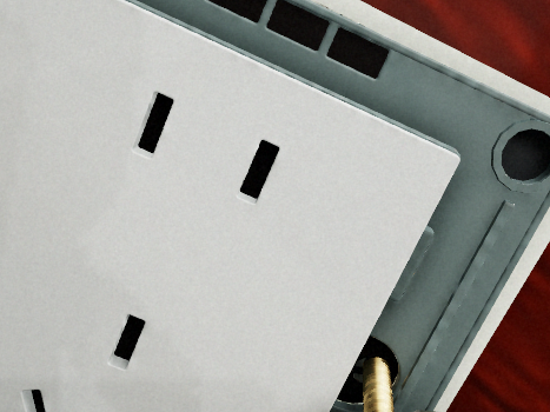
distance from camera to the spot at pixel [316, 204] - 8.2 cm.
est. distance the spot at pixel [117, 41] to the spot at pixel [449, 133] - 3.9 cm.
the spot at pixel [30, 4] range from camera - 7.8 cm.
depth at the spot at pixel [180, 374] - 8.9 cm.
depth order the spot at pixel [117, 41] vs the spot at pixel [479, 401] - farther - The spot at pixel [479, 401].
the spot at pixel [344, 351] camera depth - 8.6 cm.
